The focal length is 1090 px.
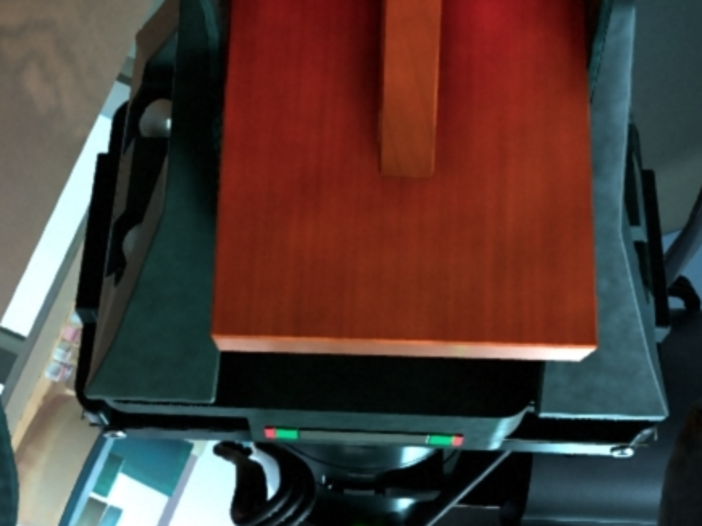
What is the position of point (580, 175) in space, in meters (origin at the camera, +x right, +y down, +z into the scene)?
(0.025, -0.009, 0.117)

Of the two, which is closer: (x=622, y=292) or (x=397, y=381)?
(x=622, y=292)

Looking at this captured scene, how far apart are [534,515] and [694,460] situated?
0.600 ft

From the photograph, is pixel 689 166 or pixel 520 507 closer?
pixel 520 507

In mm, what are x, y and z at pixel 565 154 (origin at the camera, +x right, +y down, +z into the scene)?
(23, -12, 118)

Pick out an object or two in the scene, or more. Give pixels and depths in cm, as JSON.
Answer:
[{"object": "bracket", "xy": [347, 157], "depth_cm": 11.7}]

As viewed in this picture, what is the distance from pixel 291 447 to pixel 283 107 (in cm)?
12.6

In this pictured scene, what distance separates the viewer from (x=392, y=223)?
4.56 inches

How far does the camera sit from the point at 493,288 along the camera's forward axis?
0.114 m

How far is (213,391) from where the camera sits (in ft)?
0.550

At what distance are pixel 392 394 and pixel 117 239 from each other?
51 mm

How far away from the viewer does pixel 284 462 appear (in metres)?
0.219

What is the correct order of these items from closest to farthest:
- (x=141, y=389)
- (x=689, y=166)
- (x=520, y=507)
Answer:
(x=141, y=389), (x=520, y=507), (x=689, y=166)

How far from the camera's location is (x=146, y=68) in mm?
182

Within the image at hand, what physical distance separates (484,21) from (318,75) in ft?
0.064

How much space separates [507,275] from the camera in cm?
11.5

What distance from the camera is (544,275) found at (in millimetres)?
115

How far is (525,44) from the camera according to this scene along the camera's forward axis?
4.77 inches
